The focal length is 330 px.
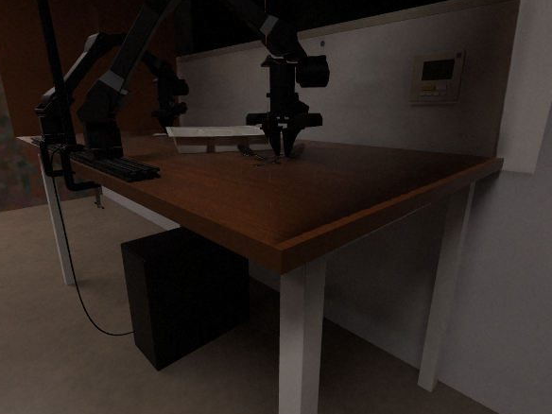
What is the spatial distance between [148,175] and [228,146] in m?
0.382

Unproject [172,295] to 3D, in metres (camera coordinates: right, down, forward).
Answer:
(-0.347, 0.295, 1.082)

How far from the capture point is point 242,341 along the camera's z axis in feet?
4.138

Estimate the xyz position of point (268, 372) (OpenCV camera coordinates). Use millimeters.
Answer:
(-26, 566, 1116)

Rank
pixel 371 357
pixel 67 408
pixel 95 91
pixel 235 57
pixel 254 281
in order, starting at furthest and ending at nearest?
1. pixel 254 281
2. pixel 235 57
3. pixel 371 357
4. pixel 67 408
5. pixel 95 91

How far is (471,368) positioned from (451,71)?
869 millimetres

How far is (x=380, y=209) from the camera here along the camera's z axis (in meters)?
0.432

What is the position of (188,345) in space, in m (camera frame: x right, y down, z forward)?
(-0.319, 0.503, 1.177)

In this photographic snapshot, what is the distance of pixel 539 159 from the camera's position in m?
0.806

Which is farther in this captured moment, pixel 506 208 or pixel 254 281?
pixel 254 281

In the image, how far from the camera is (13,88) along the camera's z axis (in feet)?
4.467

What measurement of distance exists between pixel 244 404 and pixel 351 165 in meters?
0.785

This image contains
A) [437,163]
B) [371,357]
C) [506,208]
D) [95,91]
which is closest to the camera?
[95,91]

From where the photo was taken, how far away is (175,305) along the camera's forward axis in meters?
1.099

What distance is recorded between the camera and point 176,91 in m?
1.363

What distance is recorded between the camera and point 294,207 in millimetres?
437

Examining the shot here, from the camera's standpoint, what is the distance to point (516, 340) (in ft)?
3.014

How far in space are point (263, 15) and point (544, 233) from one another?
2.748 ft

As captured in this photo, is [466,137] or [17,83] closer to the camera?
[466,137]

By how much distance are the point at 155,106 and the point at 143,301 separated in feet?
3.849

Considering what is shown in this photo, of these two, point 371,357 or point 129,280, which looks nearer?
point 129,280

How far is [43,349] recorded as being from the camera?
3.930 ft

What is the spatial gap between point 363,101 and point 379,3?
29.6 cm
